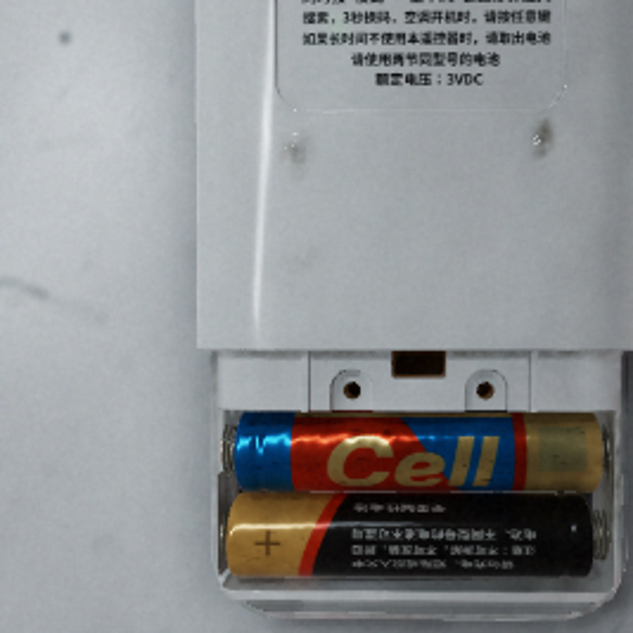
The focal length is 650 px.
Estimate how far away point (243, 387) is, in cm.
7.5
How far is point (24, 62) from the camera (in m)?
0.091
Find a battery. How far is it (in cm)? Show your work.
Pixel: (323, 534)
Edges: (225, 535), (592, 535)
Apparent size = 592 - 225 = 367 px
True size ~ 4.3 cm
Depth = focal length * true size / apparent size = 650 * 4.3 / 367 = 7.6 cm
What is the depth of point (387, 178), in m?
0.072
